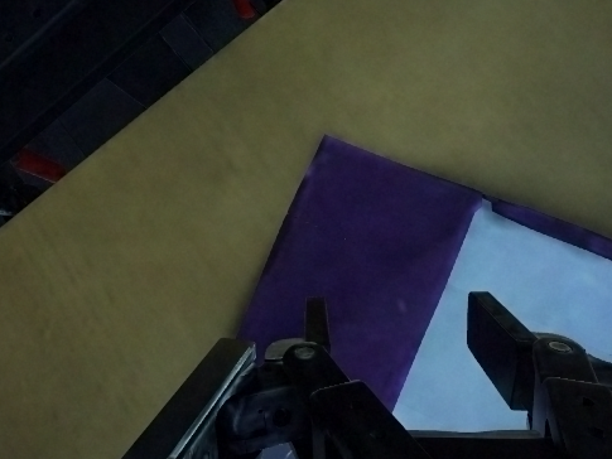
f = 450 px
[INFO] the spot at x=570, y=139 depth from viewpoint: 27.0 centimeters
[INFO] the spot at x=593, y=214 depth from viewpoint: 26.7 centimeters
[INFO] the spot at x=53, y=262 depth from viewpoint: 29.1 centimeters
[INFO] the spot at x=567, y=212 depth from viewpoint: 26.8 centimeters
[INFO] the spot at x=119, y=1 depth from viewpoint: 29.8 centimeters
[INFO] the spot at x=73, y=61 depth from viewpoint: 29.8 centimeters
